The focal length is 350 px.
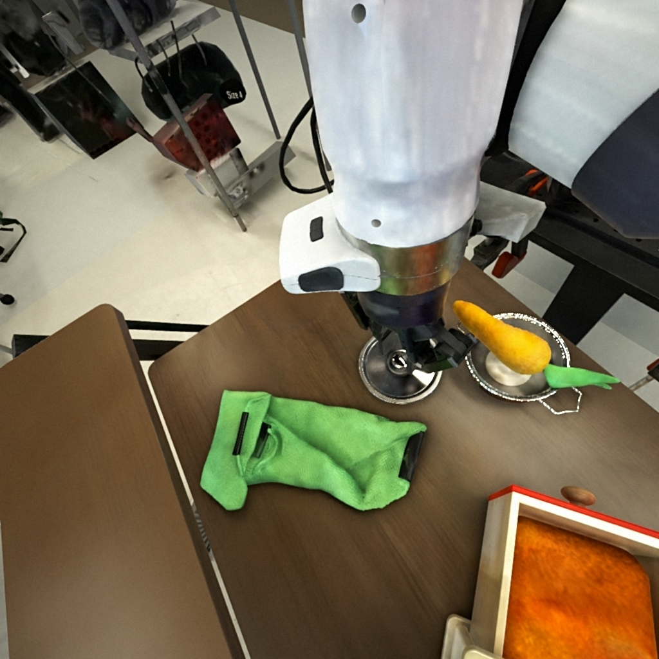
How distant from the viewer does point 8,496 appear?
30.2cm

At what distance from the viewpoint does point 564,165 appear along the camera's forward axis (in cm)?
15.8

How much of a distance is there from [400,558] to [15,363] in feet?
1.46

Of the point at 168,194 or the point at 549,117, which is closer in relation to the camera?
the point at 549,117

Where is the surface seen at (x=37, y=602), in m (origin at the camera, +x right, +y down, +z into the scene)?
(-0.215, 0.201, 0.256)

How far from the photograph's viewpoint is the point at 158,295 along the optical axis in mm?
1547

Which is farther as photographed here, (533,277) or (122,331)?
(533,277)

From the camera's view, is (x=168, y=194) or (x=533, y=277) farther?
(x=168, y=194)

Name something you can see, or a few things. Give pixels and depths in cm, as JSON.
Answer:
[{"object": "plush carrot", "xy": [510, 340], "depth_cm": 34.5}, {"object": "green cloth", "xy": [307, 455], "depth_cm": 37.2}]

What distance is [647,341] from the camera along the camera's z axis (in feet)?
3.43

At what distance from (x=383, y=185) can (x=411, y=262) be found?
0.05m

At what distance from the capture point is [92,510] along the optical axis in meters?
0.28

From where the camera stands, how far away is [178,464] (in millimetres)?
1158

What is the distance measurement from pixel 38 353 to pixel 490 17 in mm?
466

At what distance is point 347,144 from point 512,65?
0.258 ft

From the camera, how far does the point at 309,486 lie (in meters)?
0.36

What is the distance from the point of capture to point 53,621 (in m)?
0.25

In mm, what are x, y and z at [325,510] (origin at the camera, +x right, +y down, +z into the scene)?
(-4, 188, 362)
